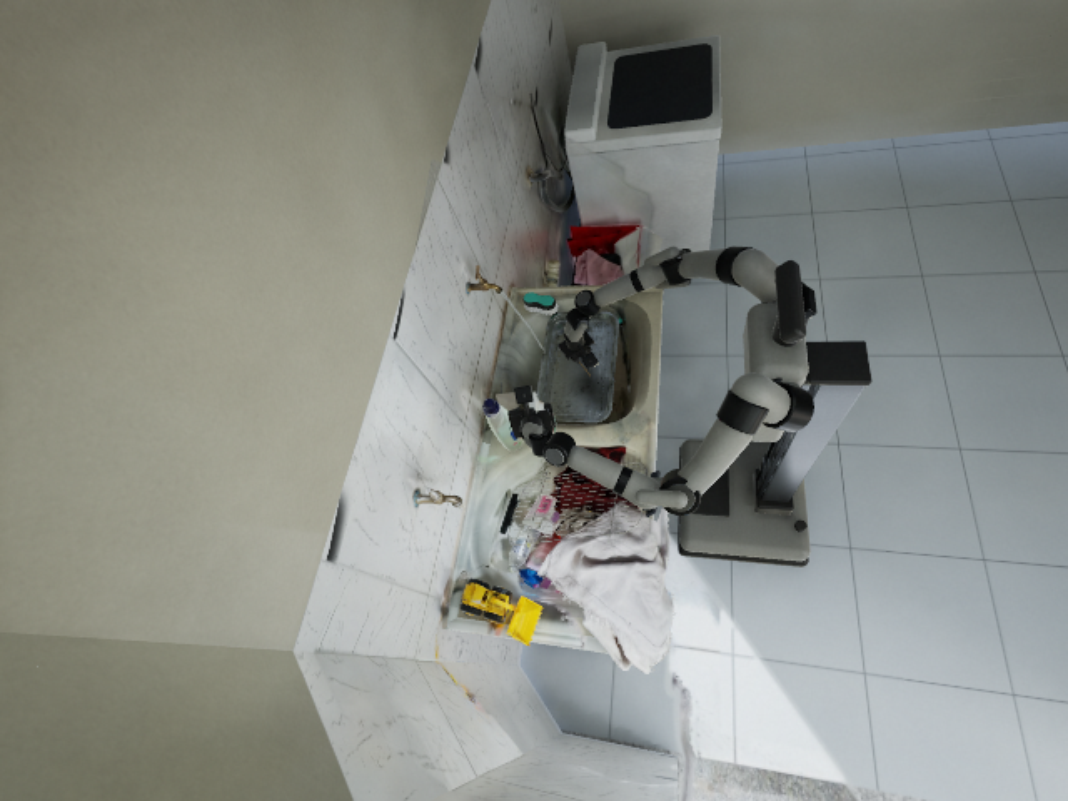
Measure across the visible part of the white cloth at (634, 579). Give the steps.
Actual size ≈ 31.7 cm
Edges: (587, 527), (672, 622)
Apparent size = sqrt((672 - 587)^2 + (622 - 527)^2) = 127 px
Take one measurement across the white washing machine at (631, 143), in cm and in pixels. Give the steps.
Actual size ≈ 61.6 cm
Edges: (566, 143), (719, 143)
Apparent size = 719 - 566 = 153 px
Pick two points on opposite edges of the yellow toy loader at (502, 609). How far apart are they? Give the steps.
Actual size ≈ 21.3 cm
Edges: (464, 590), (535, 626)
Apparent size = sqrt((535 - 464)^2 + (626 - 590)^2) = 80 px
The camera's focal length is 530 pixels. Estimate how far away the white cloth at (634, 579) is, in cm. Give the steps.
Distance = focal length * actual size / apparent size = 530 * 31.7 / 127 = 132.3 cm
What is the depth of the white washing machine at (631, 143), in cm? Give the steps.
Distance = focal length * actual size / apparent size = 530 * 61.6 / 153 = 213.4 cm
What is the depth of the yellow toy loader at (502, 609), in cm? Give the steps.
Distance = focal length * actual size / apparent size = 530 * 21.3 / 80 = 141.1 cm
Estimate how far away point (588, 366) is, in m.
1.63
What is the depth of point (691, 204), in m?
2.41
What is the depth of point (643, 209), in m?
2.47
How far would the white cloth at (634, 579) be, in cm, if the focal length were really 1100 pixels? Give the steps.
Distance = focal length * actual size / apparent size = 1100 * 31.7 / 127 = 274.6 cm
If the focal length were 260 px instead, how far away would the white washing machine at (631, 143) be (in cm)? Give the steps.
Distance = focal length * actual size / apparent size = 260 * 61.6 / 153 = 104.7 cm
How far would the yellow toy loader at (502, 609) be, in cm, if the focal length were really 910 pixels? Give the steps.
Distance = focal length * actual size / apparent size = 910 * 21.3 / 80 = 242.3 cm
